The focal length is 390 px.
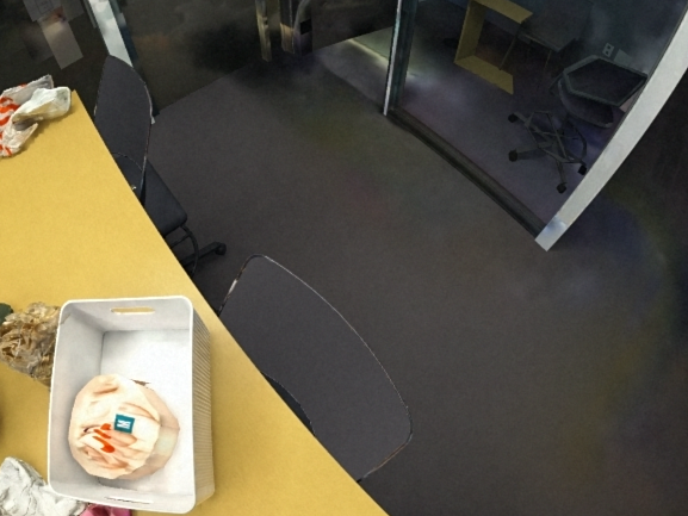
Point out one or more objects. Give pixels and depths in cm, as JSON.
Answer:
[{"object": "white cloth", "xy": [25, 509], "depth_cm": 50.6}, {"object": "white plastic bin", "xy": [173, 335], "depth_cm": 77.7}]

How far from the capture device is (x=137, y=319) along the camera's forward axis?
0.724 meters

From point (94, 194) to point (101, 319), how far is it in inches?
16.93

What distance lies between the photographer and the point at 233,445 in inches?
27.04

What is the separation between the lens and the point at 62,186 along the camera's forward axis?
0.948 meters

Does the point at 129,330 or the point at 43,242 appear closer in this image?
the point at 129,330

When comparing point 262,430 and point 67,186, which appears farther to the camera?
point 67,186

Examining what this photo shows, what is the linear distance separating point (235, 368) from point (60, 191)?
77.3 cm

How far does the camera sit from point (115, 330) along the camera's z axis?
767mm

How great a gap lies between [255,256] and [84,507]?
0.660 meters

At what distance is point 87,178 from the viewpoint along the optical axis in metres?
0.964

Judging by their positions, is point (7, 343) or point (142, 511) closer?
point (7, 343)

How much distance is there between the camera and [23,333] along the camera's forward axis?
0.539 metres

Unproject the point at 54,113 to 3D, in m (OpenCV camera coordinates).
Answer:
(-1.025, -0.497, 1.049)

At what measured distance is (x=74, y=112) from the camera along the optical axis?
1.099 m

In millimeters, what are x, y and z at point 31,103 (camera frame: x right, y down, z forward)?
(-1068, -514, 959)

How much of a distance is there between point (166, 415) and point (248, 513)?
250 mm

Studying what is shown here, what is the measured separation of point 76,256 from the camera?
2.781 feet
